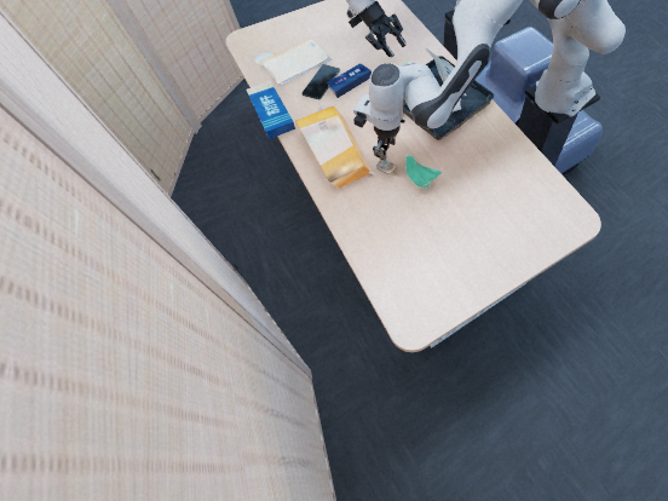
From where the picture was taken, the yellow tissue pack located at (344, 163) is about 1.36 m away.
From where the picture was taken, the white book located at (288, 67) is about 1.64 m away.
From where the picture was taken, the spot at pixel (404, 172) is about 1.39 m away.
From where the picture was taken, the spot at pixel (436, 274) is about 1.24 m away.
From where the picture was taken, the spot at pixel (327, 264) is about 2.10 m away.
